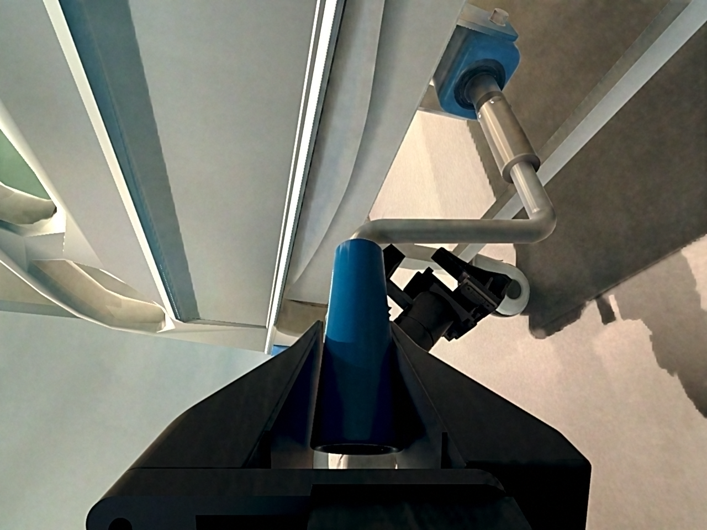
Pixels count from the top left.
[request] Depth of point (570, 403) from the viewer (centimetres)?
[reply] 57.3
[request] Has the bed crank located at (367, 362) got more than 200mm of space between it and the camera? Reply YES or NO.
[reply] NO
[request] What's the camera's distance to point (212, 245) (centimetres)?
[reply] 30.9
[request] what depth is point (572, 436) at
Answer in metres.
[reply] 0.560
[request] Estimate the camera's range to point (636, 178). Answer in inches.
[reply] 20.6
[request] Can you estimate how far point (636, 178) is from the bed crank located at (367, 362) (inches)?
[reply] 25.5
